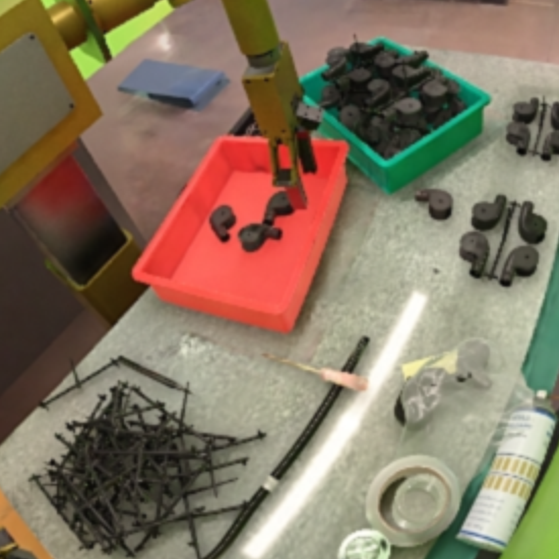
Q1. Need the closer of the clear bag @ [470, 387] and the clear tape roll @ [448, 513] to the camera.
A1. The clear tape roll

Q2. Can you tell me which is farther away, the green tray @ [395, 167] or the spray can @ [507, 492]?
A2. The green tray

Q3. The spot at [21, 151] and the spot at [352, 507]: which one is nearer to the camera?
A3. The spot at [352, 507]

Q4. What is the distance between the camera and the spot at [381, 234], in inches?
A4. 30.2 in

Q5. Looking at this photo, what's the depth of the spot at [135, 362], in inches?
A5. 28.4 in

